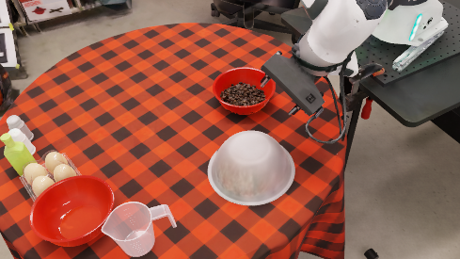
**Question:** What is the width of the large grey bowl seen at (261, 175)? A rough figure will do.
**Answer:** 0.17 m

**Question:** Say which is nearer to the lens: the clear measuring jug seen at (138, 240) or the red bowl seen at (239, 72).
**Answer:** the clear measuring jug

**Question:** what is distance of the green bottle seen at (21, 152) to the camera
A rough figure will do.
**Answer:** 0.87 m

